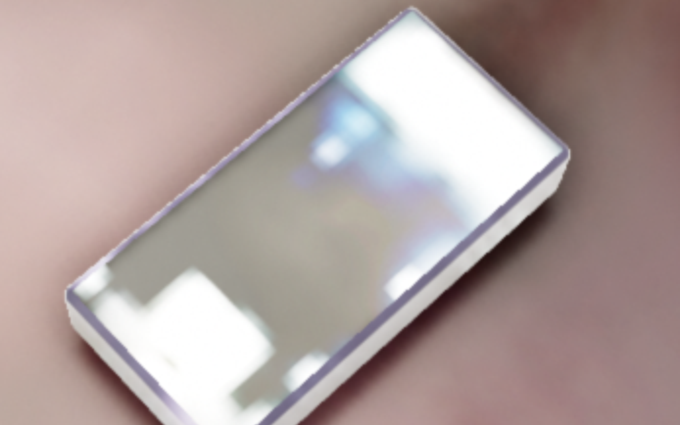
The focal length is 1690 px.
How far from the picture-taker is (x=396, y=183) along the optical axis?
14.54 inches

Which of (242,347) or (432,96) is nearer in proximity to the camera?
(242,347)

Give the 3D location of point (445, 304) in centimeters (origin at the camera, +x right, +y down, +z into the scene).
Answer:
(2.4, 2.1, 38.1)

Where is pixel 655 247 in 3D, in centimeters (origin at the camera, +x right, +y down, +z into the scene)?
(7.2, 0.8, 38.9)

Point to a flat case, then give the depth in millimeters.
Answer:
(451,157), 372 millimeters

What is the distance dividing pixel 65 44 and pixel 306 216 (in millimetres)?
81

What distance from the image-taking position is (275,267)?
360mm

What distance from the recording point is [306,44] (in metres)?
0.41

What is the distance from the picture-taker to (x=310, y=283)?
35.9 centimetres

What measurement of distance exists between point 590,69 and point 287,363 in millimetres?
112

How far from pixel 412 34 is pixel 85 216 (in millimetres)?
86

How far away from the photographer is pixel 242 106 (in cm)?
39.8

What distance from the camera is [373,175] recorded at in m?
0.37

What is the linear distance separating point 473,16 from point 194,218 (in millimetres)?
94

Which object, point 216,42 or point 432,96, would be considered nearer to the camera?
point 432,96

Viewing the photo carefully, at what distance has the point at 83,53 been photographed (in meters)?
0.40

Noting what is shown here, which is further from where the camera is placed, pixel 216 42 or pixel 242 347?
pixel 216 42

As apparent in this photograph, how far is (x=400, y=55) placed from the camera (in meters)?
0.38
